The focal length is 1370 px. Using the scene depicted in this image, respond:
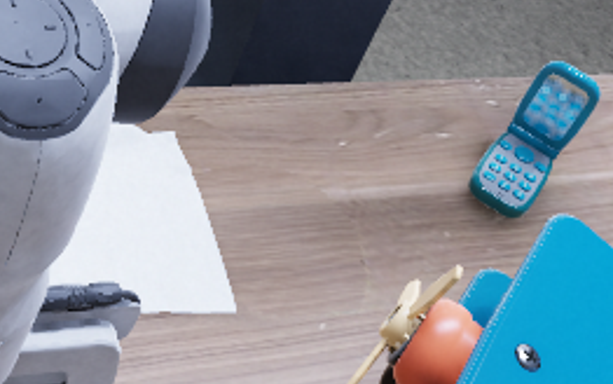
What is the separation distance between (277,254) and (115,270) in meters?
0.12

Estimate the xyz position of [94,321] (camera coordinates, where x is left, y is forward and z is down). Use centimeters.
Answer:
(9.3, 60.3, 5.7)

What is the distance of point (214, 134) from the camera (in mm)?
1012

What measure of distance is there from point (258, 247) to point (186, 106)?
5.26 inches

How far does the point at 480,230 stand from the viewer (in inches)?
40.95

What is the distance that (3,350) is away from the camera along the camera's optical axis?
1.722 feet

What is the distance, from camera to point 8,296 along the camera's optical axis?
0.50m

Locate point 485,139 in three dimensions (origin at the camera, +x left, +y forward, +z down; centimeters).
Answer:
(-14.3, 111.0, -4.3)

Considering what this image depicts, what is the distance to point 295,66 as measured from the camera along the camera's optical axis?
1.34 metres

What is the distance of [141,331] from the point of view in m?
0.88

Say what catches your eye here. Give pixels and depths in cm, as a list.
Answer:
- teal flip phone (511,167): 107.4 cm

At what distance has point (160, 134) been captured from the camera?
38.78 inches

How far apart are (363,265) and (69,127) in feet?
1.81

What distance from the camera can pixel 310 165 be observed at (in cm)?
102.5

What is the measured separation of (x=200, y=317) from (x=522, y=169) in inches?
12.33
